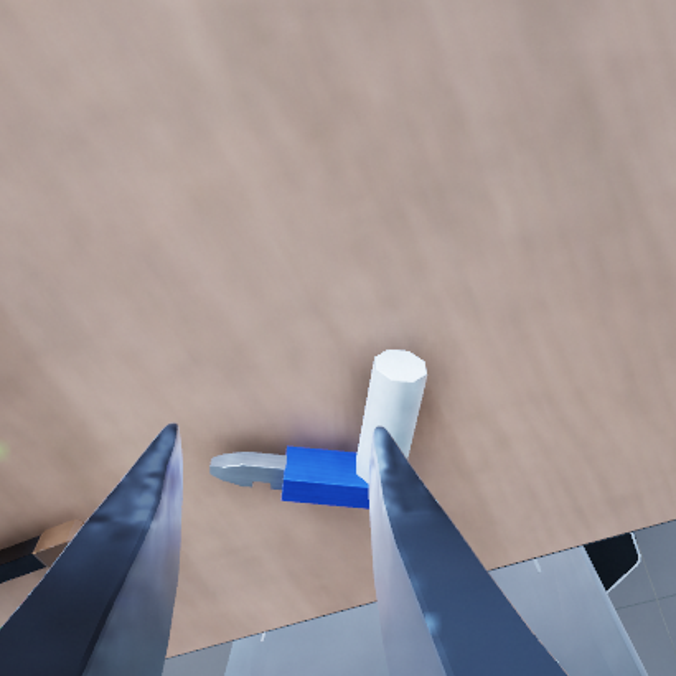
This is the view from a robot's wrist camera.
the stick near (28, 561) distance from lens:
19.3 centimeters
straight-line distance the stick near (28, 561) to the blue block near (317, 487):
9.2 centimeters
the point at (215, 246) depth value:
14.3 centimeters
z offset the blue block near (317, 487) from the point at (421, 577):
8.6 centimeters
